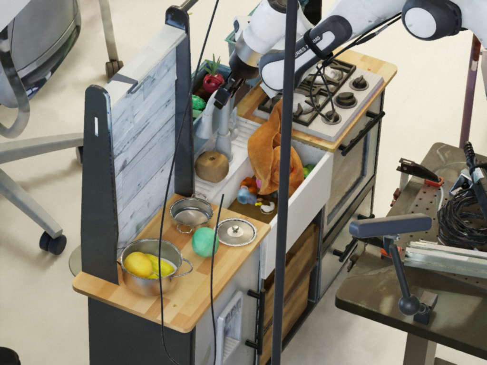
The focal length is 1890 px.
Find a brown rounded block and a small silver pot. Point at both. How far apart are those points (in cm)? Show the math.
Brown rounded block: at (212, 163), depth ≈ 438.2 cm
Small silver pot: at (191, 212), depth ≈ 433.2 cm
Difference in the image plane ≈ 12.3 cm
Depth difference = 438.2 − 433.2 = 5.0 cm
Total distance = √(difference in the image plane² + depth difference²) = √(12.3² + 5.0²) = 13.3 cm
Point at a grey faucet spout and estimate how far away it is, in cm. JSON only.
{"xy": [207, 129], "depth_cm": 432.6}
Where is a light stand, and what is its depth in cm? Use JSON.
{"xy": [291, 51], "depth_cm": 318.8}
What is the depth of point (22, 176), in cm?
531.7
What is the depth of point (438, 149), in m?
4.335
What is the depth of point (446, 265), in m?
3.991
